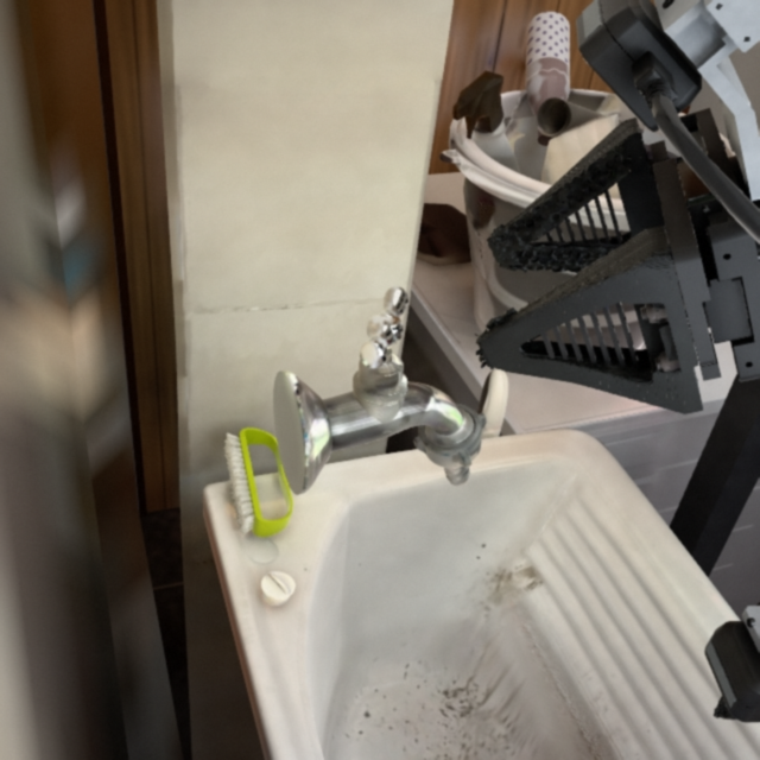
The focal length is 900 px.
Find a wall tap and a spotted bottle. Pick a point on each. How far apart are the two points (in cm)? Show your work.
Wall tap: at (362, 416), depth: about 39.9 cm
Spotted bottle: at (555, 45), depth: about 106.3 cm
Gap in the image plane: about 46.6 cm
Depth gap = 106.3 - 39.9 = 66.4 cm
Distance = sqrt(gap in the image plane^2 + depth gap^2) = sqrt(46.6^2 + 66.4^2) = 81.1 cm
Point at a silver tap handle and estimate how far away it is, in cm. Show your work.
Position in the image: (372, 355)
Edge pixels: (369, 318), (401, 337)
Span in pixels = sqrt((401 - 369)^2 + (337 - 318)^2) = 37 px
Real span: about 1.6 cm
Distance = focal length * real span / span in pixels = 900 * 1.6 / 37 = 38.9 cm
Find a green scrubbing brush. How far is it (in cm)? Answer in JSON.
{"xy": [249, 519], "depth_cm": 71.7}
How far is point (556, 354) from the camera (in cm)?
33.5
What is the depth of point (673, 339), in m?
0.30
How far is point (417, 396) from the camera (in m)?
0.41
